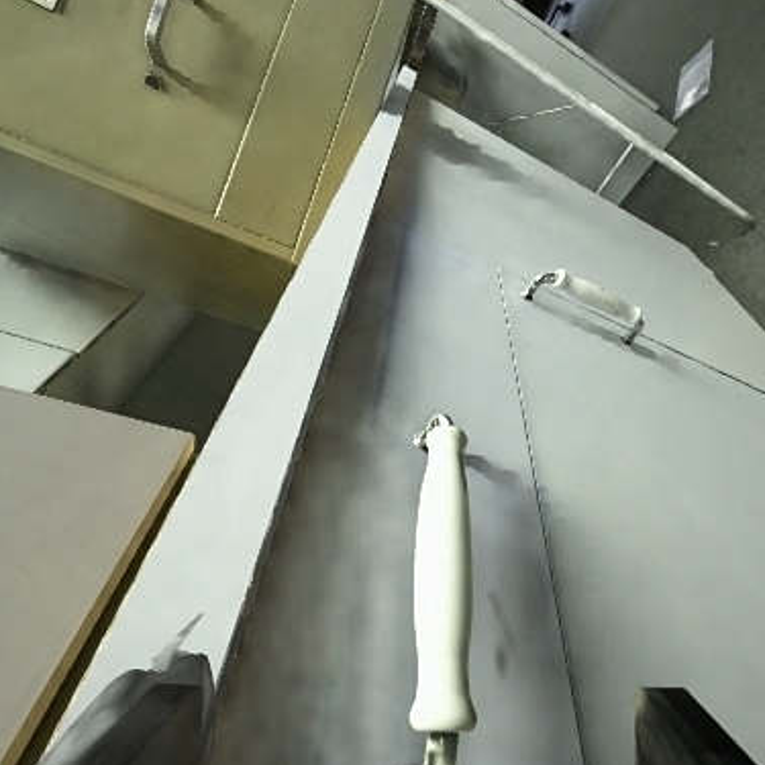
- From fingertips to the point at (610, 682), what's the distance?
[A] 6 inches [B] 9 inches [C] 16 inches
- A
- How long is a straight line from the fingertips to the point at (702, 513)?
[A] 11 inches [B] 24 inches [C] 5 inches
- A
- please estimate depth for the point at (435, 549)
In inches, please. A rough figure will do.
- 5 inches
